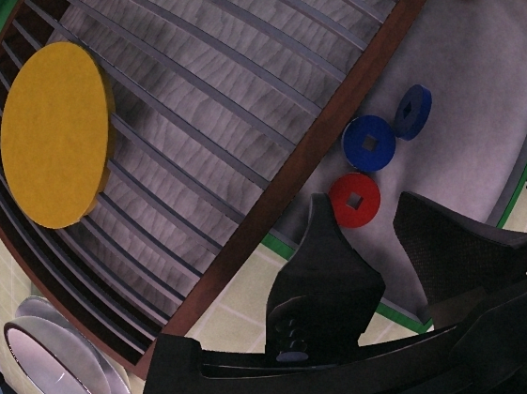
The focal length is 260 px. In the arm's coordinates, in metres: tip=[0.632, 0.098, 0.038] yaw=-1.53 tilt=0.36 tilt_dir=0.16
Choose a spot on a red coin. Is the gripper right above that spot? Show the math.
Red coin: pixel (364, 184)
Spot straight below the gripper: (353, 201)
Gap right in the picture ≈ 0.004 m
Gap up in the picture ≈ 0.011 m
Picture right, in the arm's axes = (cos(yaw), sin(yaw)) = (cos(-1.53), sin(-1.53)) = (0.041, -0.999)
Picture up, in the arm's axes = (-sin(yaw), cos(yaw)) = (0.999, 0.041)
Move = gap right * picture right + gap up * picture up = 0.004 * (0.041, -0.999) + 0.011 * (0.999, 0.041) = (0.011, -0.004) m
New position = tip + move = (0.632, 0.098) + (0.011, -0.004) = (0.643, 0.094) m
Length of the move = sqrt(0.011^2 + (-0.004)^2) = 0.012 m
Lined up (within 0.02 m)? 0.012 < 0.02, so yes
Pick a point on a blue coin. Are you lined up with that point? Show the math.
Blue coin: pixel (359, 161)
Spot straight below the gripper: (353, 201)
Gap right in the picture ≈ 0.001 m
Gap up in the picture ≈ 0.022 m
Picture right, in the arm's axes = (cos(yaw), sin(yaw)) = (cos(-1.53), sin(-1.53)) = (0.041, -0.999)
Picture up, in the arm's axes = (-sin(yaw), cos(yaw)) = (0.999, 0.041)
Move = gap right * picture right + gap up * picture up = 0.001 * (0.041, -0.999) + 0.022 * (0.999, 0.041) = (0.022, 0.000) m
New position = tip + move = (0.632, 0.098) + (0.022, 0.000) = (0.654, 0.098) m
Length of the move = sqrt(0.022^2 + 0.000^2) = 0.022 m
Lined up (within 0.02 m)? 0.022 >= 0.02, so no
